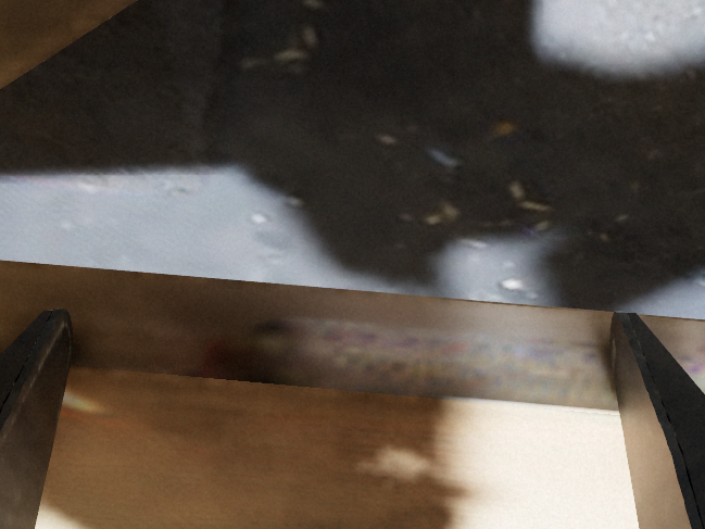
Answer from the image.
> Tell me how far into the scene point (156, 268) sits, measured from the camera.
41.8 centimetres.
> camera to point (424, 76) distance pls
34.9 centimetres.
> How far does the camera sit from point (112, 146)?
37.0 centimetres.
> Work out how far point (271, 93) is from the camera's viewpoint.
35.4 centimetres.
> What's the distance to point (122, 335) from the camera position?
16.7 centimetres.
